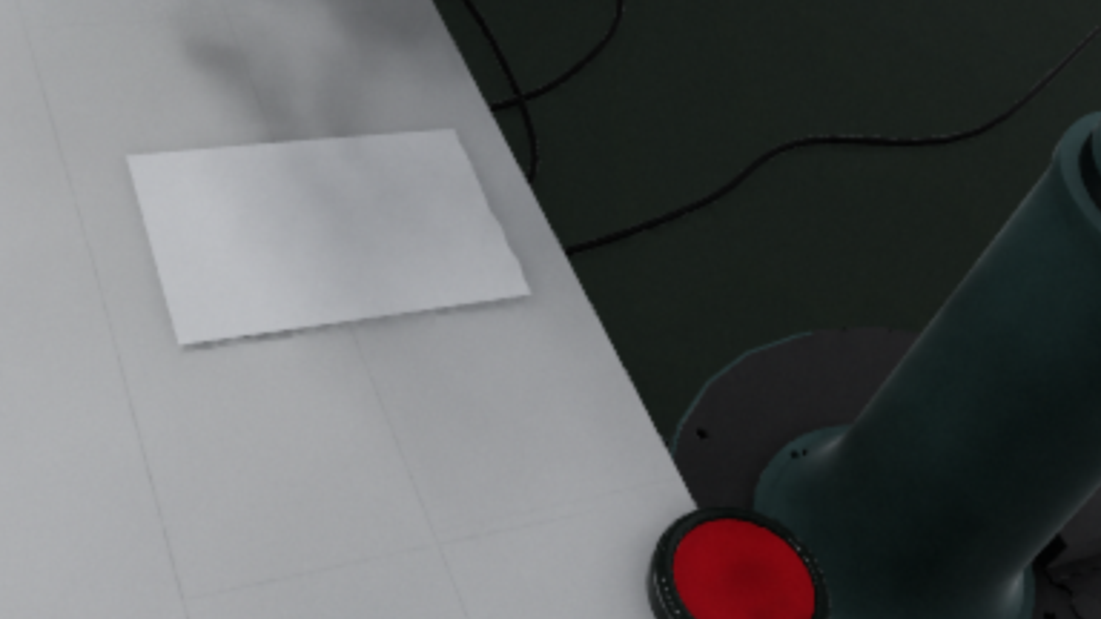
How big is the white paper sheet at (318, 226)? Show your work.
True size ≈ 14.6 cm
Opposite edges: (152, 250), (487, 202)
Size in pixels = sqrt((487 - 152)^2 + (250 - 202)^2) = 338 px
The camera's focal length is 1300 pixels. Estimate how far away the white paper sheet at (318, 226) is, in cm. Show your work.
Distance from the camera = focal length * true size / size in pixels = 1300 * 14.6 / 338 = 56.2 cm
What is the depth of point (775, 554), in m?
0.489
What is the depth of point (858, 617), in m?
1.024
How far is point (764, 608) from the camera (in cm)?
47.3
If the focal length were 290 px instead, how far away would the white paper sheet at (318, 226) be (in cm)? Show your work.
Distance from the camera = focal length * true size / size in pixels = 290 * 14.6 / 338 = 12.5 cm
